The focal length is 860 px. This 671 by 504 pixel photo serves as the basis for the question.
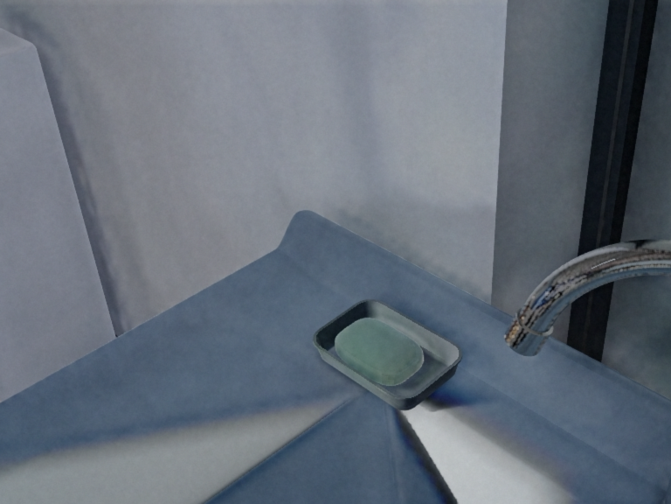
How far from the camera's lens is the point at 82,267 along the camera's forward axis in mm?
1685

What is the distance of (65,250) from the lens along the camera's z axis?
1643 millimetres

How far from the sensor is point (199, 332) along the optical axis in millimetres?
863

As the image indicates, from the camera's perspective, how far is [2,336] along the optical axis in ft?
5.299

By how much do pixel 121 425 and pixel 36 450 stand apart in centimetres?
7.6

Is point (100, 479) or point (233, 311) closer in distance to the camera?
point (100, 479)

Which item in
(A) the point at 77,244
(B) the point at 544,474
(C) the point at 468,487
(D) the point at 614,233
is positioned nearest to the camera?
(B) the point at 544,474

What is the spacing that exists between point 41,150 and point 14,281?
257 mm

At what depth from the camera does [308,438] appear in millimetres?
753

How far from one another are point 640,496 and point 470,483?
0.141m

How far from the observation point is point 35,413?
30.72 inches

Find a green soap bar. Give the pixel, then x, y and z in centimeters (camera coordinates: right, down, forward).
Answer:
[391, 361], at (5.1, 9.9, 77.6)

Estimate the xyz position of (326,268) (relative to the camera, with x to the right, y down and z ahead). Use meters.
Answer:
(-0.010, 0.017, 0.926)

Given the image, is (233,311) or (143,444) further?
(233,311)

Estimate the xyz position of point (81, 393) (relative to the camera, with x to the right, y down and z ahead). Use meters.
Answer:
(-0.239, 0.133, 0.800)

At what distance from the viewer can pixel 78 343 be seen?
1.750 m

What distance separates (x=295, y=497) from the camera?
0.741m

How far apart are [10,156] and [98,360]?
2.580 ft
